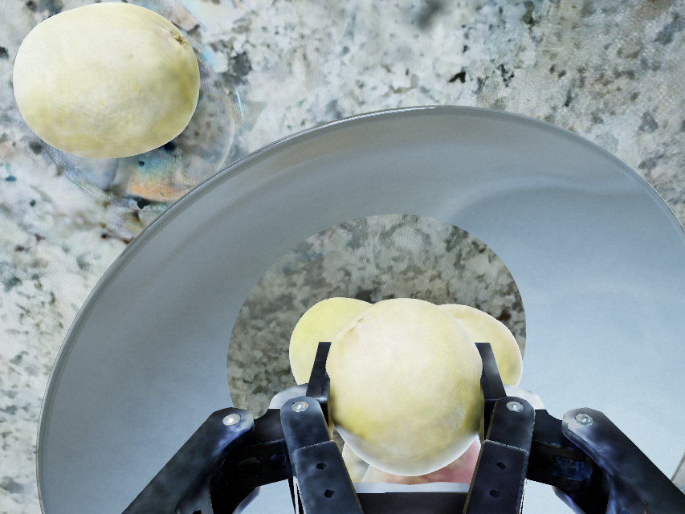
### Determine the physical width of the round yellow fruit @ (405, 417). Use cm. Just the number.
5.0

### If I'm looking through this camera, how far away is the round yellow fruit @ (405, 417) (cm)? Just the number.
15.0

